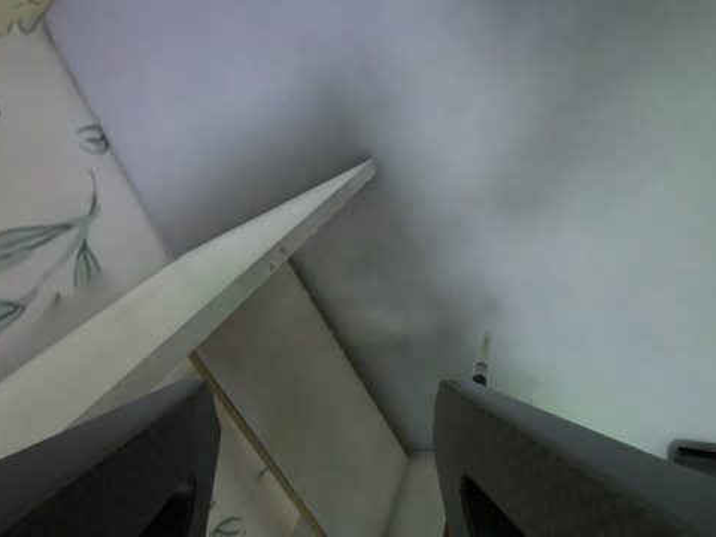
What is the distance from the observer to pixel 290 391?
0.368 meters

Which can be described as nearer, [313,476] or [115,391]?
[115,391]

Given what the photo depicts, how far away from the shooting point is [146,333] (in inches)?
7.08

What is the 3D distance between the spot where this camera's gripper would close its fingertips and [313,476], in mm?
329

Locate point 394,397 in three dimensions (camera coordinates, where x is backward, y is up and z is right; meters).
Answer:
(-0.465, -0.135, 0.037)

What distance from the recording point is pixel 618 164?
0.295 m

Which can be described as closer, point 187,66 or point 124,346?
point 124,346

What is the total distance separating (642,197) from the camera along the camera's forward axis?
11.82 inches

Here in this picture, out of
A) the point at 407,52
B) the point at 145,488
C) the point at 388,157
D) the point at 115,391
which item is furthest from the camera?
the point at 388,157

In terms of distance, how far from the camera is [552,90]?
0.286 m

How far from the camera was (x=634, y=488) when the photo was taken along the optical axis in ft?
0.106

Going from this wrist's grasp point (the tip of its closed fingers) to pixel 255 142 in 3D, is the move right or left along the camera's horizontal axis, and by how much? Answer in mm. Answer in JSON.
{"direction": "left", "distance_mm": 84}

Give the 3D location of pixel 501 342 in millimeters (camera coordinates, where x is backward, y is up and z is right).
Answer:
(-388, -63, 121)

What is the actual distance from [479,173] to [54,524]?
12.92 inches

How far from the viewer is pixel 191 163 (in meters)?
0.406

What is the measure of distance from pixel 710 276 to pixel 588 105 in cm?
14.1

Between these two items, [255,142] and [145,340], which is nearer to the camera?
[145,340]

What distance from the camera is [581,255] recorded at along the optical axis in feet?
1.085

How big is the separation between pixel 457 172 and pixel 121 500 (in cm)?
32.1

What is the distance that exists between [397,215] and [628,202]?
0.155m

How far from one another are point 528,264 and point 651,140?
0.357 ft

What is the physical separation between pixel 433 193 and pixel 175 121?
0.243m

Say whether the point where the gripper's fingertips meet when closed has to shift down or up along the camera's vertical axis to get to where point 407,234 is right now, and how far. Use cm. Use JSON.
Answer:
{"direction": "up", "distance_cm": 5.2}

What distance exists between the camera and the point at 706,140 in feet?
0.903

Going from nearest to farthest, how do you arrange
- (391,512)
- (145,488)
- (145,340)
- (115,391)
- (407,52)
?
(145,488)
(115,391)
(145,340)
(407,52)
(391,512)

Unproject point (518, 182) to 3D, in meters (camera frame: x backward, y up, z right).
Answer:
(-0.320, 0.060, 0.111)

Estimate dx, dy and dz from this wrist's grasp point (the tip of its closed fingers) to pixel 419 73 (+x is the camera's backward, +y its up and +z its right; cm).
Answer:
(-23.5, 15.7, 4.7)
